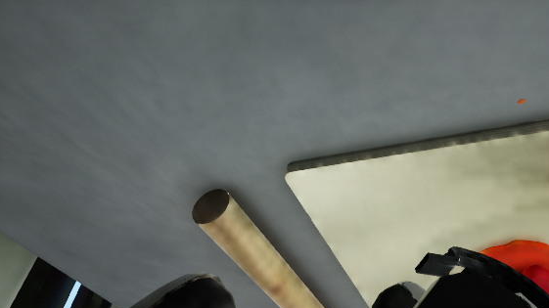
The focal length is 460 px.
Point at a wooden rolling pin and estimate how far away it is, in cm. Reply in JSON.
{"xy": [212, 210], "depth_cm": 27.5}
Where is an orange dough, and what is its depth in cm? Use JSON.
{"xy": [525, 254], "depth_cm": 27.8}
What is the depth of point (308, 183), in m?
0.258
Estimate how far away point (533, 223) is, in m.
0.259
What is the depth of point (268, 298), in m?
0.409
